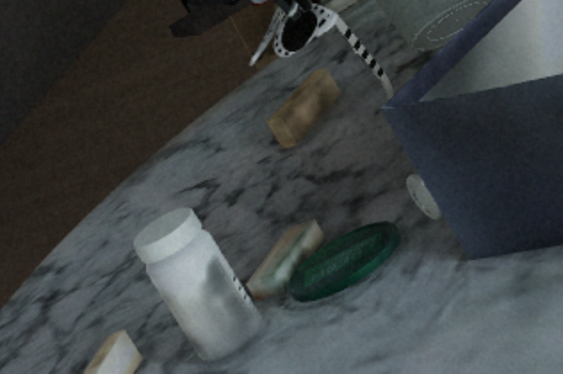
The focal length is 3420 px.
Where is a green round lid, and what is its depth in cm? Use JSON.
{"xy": [334, 268], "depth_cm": 229.2}
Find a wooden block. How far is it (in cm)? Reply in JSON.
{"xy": [321, 84], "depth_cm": 263.4}
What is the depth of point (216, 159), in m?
2.68
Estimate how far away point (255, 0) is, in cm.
243.4
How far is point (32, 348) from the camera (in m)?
2.50
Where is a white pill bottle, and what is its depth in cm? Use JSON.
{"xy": [225, 314], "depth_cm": 225.6}
